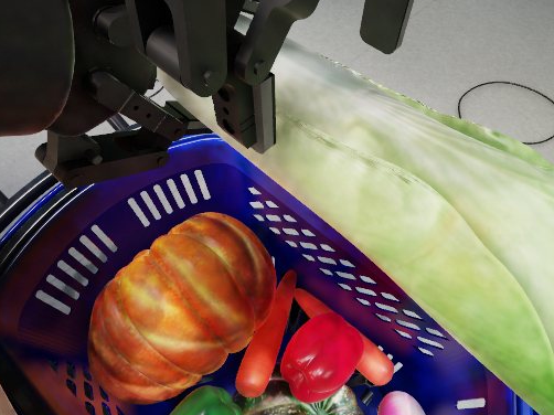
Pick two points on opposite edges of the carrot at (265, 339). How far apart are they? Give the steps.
True size ≈ 16.0 cm
Endpoints: (246, 397), (289, 270)
Size in pixels = √((289 - 246)² + (397 - 270)²) = 134 px
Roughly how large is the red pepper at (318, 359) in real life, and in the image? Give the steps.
True size ≈ 9.5 cm
Endpoints: (291, 391), (348, 325)
Size in pixels = √((348 - 291)² + (391 - 325)²) = 87 px
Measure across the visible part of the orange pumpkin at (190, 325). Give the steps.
True size ≈ 14.0 cm
Endpoints: (134, 257), (222, 364)
Size in pixels = √((222 - 134)² + (364 - 257)²) = 139 px
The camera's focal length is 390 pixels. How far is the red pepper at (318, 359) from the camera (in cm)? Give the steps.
Depth = focal length · true size / size in pixels = 390 · 9.5 / 87 = 42.6 cm
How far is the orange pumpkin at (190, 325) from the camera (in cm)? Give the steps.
Depth = focal length · true size / size in pixels = 390 · 14.0 / 139 = 39.3 cm
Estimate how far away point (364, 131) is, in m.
0.154
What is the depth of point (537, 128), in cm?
95.5
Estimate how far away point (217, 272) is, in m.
0.383
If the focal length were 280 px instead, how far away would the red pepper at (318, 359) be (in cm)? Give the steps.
Depth = focal length · true size / size in pixels = 280 · 9.5 / 87 = 30.6 cm
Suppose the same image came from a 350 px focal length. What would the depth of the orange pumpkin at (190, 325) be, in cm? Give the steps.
Depth = focal length · true size / size in pixels = 350 · 14.0 / 139 = 35.3 cm
